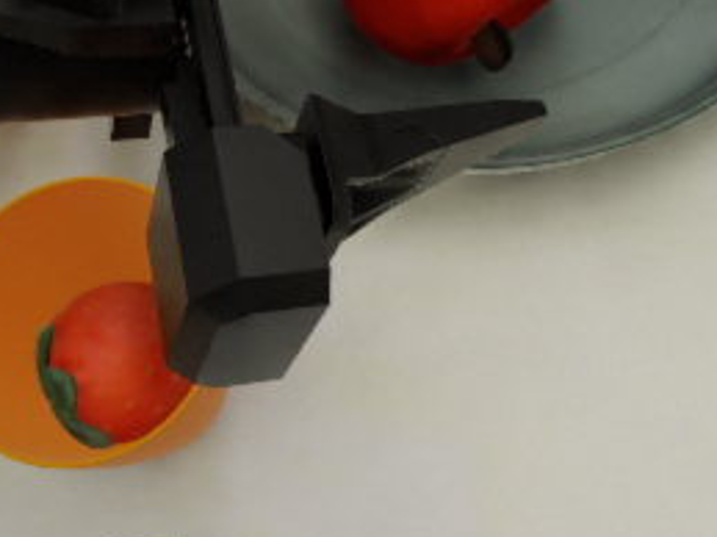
Depth estimate for the surface at (89, 12), please.
~22.2cm

How far does the camera sit from the surface at (549, 308)?
~35.7cm

Depth of the surface at (386, 352) from the viewer?
~35.7cm

Give me the depth of the surface at (455, 9).
~32.2cm

Say how far the surface at (89, 12) is from the surface at (272, 413).
~16.7cm

What's the range from the camera to the surface at (629, 325)?
~35.4cm

